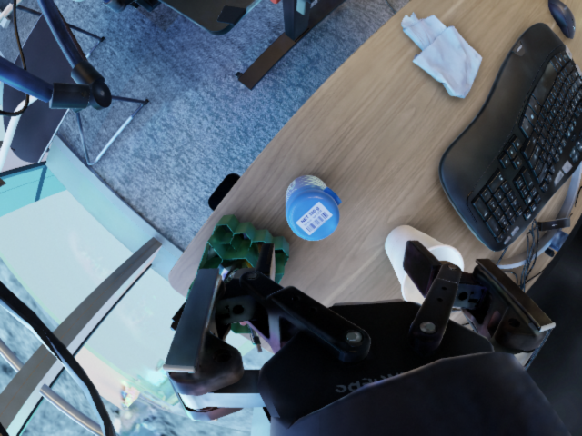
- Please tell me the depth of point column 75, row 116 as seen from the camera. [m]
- 0.950 meters
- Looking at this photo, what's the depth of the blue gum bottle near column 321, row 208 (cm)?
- 24.6 centimeters
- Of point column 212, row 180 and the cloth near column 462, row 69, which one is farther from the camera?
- point column 212, row 180
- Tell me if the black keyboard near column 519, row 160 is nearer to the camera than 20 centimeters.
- no
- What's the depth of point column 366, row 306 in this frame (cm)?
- 9.4 centimeters
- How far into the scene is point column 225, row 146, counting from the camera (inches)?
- 40.8 inches
